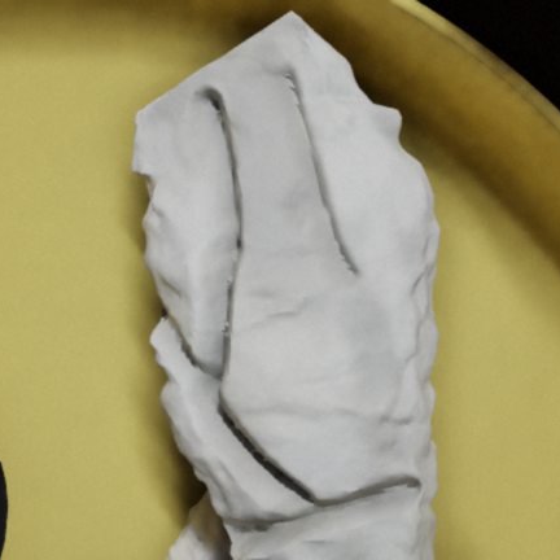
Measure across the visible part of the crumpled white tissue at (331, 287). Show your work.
Physical span ≈ 3.4 cm
Edge pixels: (162, 302), (435, 278)
Span in the image = √((435 - 162)² + (302 - 278)²) = 274 px
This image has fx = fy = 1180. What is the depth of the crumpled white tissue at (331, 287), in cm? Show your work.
Distance = focal length × physical span / span in the image = 1180 × 3.4 / 274 = 14.6 cm
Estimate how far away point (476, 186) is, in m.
0.162
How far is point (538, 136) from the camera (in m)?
0.148
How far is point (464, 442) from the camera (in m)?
0.167
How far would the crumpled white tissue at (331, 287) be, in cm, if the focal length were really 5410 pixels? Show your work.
Distance = focal length × physical span / span in the image = 5410 × 3.4 / 274 = 67.1 cm
